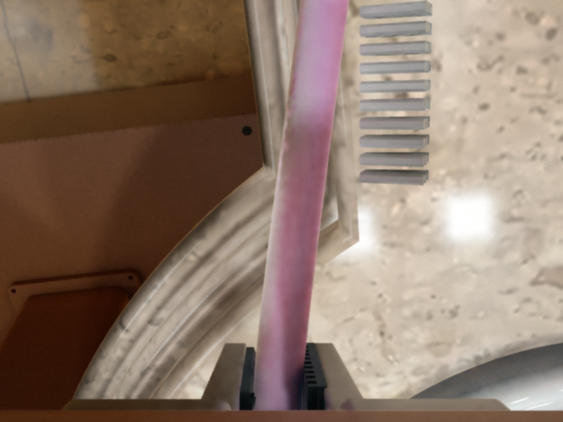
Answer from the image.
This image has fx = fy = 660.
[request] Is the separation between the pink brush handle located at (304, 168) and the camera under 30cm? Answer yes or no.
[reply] Yes
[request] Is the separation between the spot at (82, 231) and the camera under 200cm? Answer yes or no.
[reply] Yes
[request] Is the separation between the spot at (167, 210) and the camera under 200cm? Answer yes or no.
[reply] Yes
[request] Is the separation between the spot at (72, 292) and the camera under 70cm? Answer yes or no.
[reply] No
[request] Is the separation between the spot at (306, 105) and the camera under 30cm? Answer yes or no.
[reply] Yes
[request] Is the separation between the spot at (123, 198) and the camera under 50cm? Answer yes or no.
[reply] No
